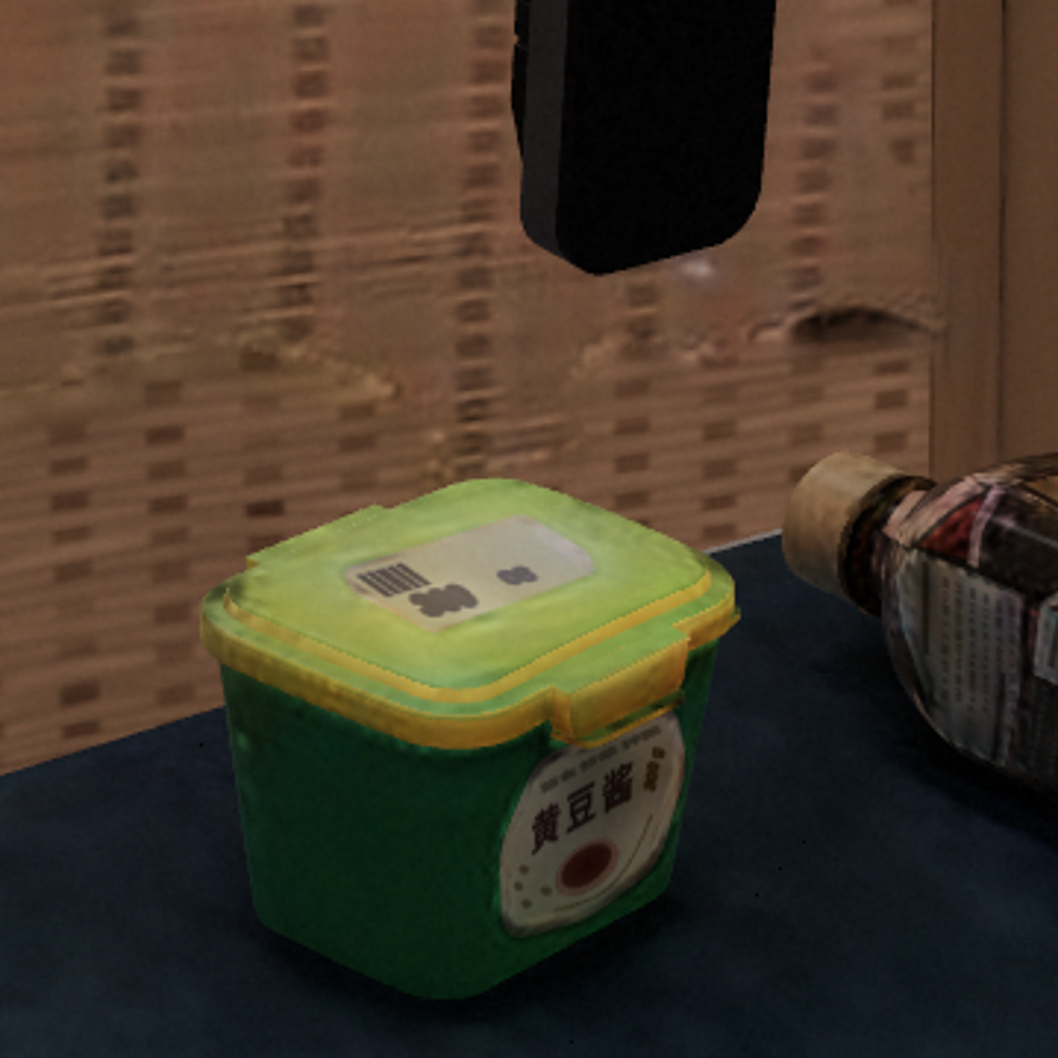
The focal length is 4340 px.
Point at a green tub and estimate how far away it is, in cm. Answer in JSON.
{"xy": [409, 695], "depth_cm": 79.1}
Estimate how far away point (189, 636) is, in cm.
151.8
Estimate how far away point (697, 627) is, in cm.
83.0
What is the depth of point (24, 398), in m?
1.457
